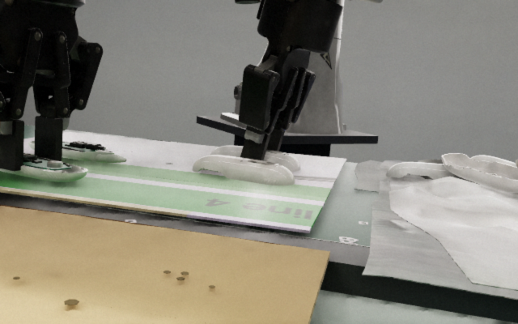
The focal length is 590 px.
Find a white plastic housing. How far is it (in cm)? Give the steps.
Pixel: (239, 170)
Opposite edges: (195, 162), (293, 177)
Apparent size = √((293 − 195)² + (177 − 162)²) = 99 px
Real size ≈ 9.4 cm
Distance from the camera = focal length × real size ÷ apparent size = 590 × 9.4 ÷ 99 = 56.0 cm
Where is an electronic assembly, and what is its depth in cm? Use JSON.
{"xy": [98, 151], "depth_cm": 55.0}
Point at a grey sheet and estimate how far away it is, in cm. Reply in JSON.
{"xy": [367, 172], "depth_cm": 63.0}
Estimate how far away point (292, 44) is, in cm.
53.9
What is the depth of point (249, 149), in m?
0.582
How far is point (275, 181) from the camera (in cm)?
50.8
